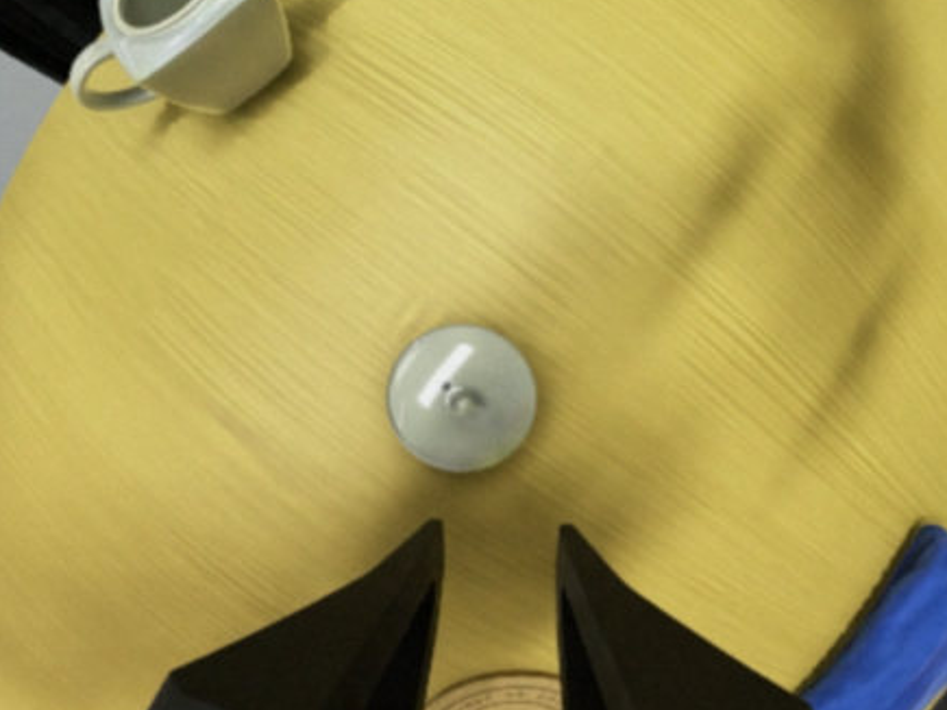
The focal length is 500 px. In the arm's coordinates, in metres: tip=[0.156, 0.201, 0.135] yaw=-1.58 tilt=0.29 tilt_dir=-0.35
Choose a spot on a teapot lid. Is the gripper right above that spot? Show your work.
Teapot lid: at (445, 406)
Spot straight below the gripper: (487, 453)
Error right in the image ≈ -0.016 m
Error up in the image ≈ 0.018 m
Image right, in the arm's axes = (cos(yaw), sin(yaw)) = (cos(-1.58), sin(-1.58)) = (-0.009, -1.000)
Image up, in the arm's axes = (-sin(yaw), cos(yaw)) = (1.000, -0.009)
Move = error right · image right + error up · image up = -0.016 · (-0.009, -1.000) + 0.018 · (1.000, -0.009) = (0.018, 0.016) m
Target = tip + move = (0.156, 0.201) + (0.018, 0.016) = (0.174, 0.217) m
Distance to move = √(0.018² + 0.016²) = 0.024 m
Lined up (within 0.02 m)? 0.024 ≥ 0.02, so no
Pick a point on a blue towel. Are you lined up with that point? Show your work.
Blue towel: at (924, 628)
Spot straight below the gripper: (487, 453)
Error right in the image ≈ 0.252 m
Error up in the image ≈ -0.122 m
Image right, in the arm's axes = (cos(yaw), sin(yaw)) = (cos(-1.58), sin(-1.58)) = (-0.009, -1.000)
Image up, in the arm's axes = (-sin(yaw), cos(yaw)) = (1.000, -0.009)
Move = error right · image right + error up · image up = 0.252 · (-0.009, -1.000) + (-0.122) · (1.000, -0.009) = (-0.124, -0.251) m
Target = tip + move = (0.156, 0.201) + (-0.124, -0.251) = (0.032, -0.050) m
Distance to move = √((-0.124)² + (-0.251)²) = 0.280 m
Lined up (within 0.02 m)? 0.280 ≥ 0.02, so no
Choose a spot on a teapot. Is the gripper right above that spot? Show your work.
Teapot: at (162, 7)
Spot straight below the gripper: (487, 453)
Error right in the image ≈ -0.146 m
Error up in the image ≈ 0.180 m
Image right, in the arm's axes = (cos(yaw), sin(yaw)) = (cos(-1.58), sin(-1.58)) = (-0.009, -1.000)
Image up, in the arm's axes = (-sin(yaw), cos(yaw)) = (1.000, -0.009)
Move = error right · image right + error up · image up = -0.146 · (-0.009, -1.000) + 0.180 · (1.000, -0.009) = (0.181, 0.144) m
Target = tip + move = (0.156, 0.201) + (0.181, 0.144) = (0.337, 0.345) m
Distance to move = √(0.181² + 0.144²) = 0.231 m
Lined up (within 0.02 m)? 0.231 ≥ 0.02, so no
